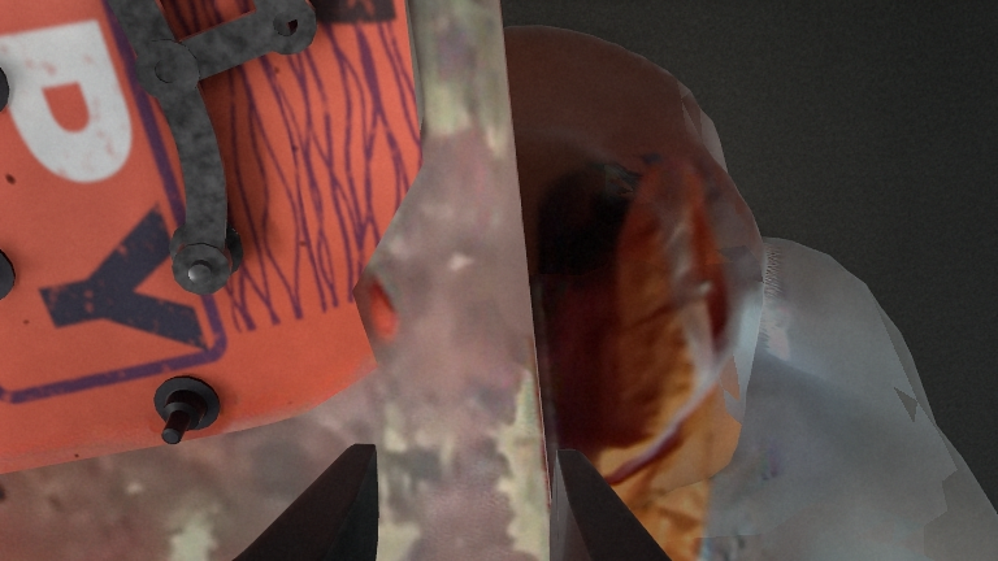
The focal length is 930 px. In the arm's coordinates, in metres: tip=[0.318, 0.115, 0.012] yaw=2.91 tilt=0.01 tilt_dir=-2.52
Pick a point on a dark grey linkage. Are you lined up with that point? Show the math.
Dark grey linkage: at (202, 157)
Spot straight below the gripper: (477, 181)
Offset right in the picture ≈ -0.050 m
Offset up in the picture ≈ 0.015 m
Picture right, in the arm's axes = (cos(yaw), sin(yaw)) = (cos(2.91), sin(2.91)) = (-0.973, 0.230)
Picture up, in the arm's axes = (-sin(yaw), cos(yaw)) = (-0.230, -0.973)
Move = offset right * picture right + offset up * picture up = -0.050 * (-0.973, 0.230) + 0.015 * (-0.230, -0.973) = (0.045, -0.026) m
Target = tip + move = (0.318, 0.115) + (0.045, -0.026) = (0.363, 0.089) m
Length of the move = sqrt(0.045^2 + (-0.026)^2) = 0.052 m
Lined up (within 0.02 m)? 0.052 >= 0.02, so no
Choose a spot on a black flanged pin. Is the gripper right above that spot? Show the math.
Black flanged pin: at (179, 407)
Spot straight below the gripper: (477, 181)
Offset right in the picture ≈ -0.063 m
Offset up in the picture ≈ -0.044 m
Picture right, in the arm's axes = (cos(yaw), sin(yaw)) = (cos(2.91), sin(2.91)) = (-0.973, 0.230)
Picture up, in the arm's axes = (-sin(yaw), cos(yaw)) = (-0.230, -0.973)
Move = offset right * picture right + offset up * picture up = -0.063 * (-0.973, 0.230) + (-0.044) * (-0.230, -0.973) = (0.071, 0.028) m
Target = tip + move = (0.318, 0.115) + (0.071, 0.028) = (0.389, 0.143) m
Length of the move = sqrt(0.071^2 + 0.028^2) = 0.076 m
Lined up (within 0.02 m)? 0.076 >= 0.02, so no
